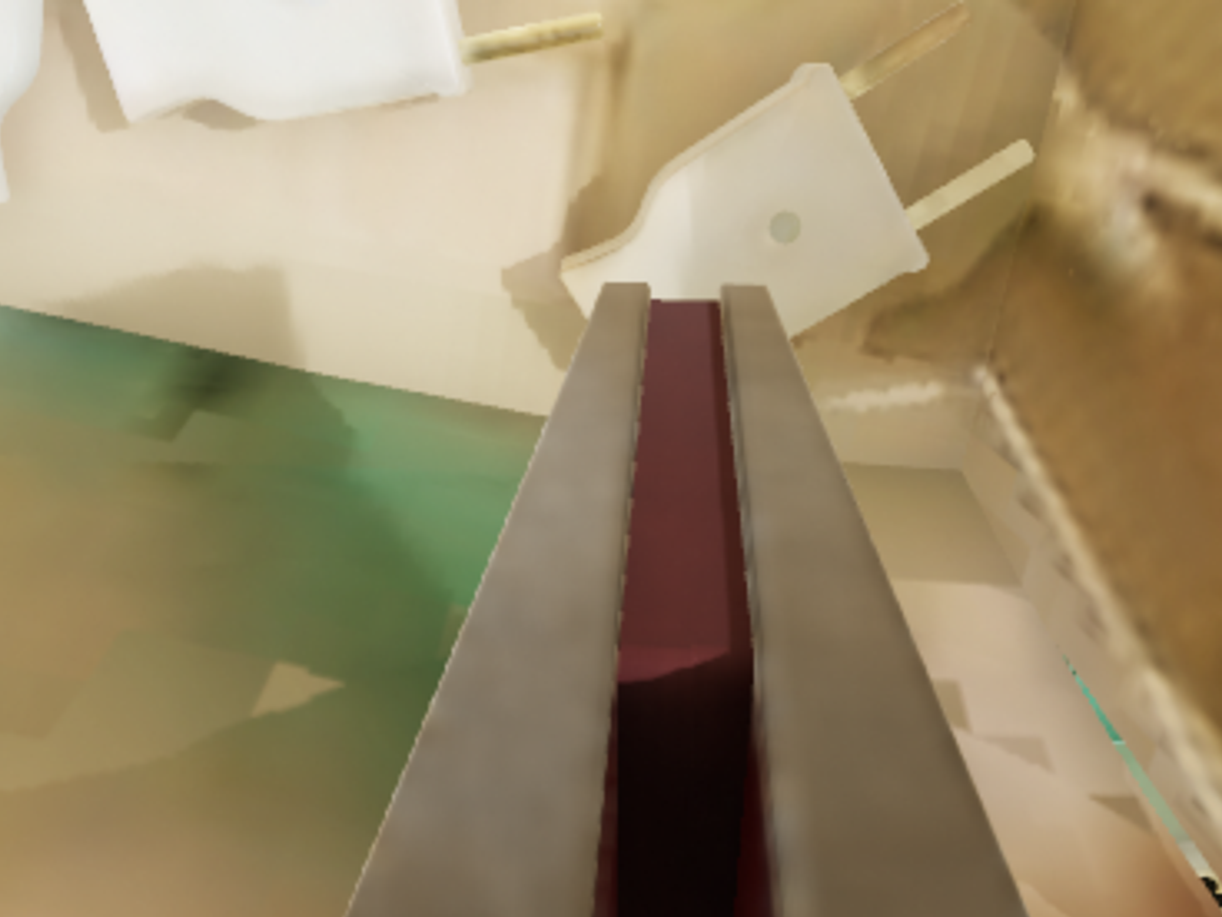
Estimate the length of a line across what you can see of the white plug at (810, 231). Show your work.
Physical size: about 2.8 cm
Opposite edges: (747, 110), (849, 304)
Size in pixels = sqrt((849 - 747)^2 + (304 - 110)^2) = 219 px
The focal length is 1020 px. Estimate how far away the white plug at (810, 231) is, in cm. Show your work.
Distance = focal length * physical size / size in pixels = 1020 * 2.8 / 219 = 13.0 cm
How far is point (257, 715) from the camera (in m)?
0.101
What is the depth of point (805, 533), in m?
0.043
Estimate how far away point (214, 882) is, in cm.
8.4
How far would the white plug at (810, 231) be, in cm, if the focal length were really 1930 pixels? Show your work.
Distance = focal length * physical size / size in pixels = 1930 * 2.8 / 219 = 24.7 cm
